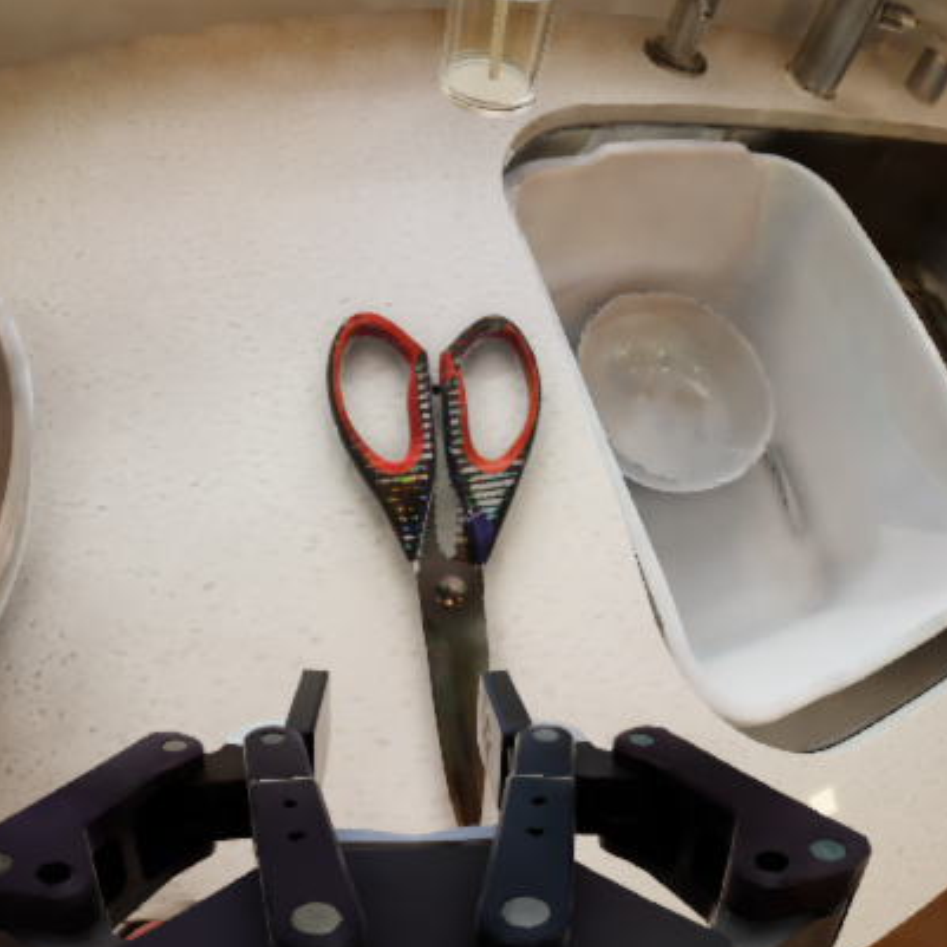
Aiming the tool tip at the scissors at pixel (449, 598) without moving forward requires 18mm right and 8mm up.
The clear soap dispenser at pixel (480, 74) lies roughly 332mm from the fingertips.
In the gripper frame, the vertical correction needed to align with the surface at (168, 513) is 34mm up.
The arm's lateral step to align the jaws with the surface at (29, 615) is 147mm left.
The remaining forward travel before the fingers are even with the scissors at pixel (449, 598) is 73mm.
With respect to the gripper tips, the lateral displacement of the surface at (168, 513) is 93mm left.
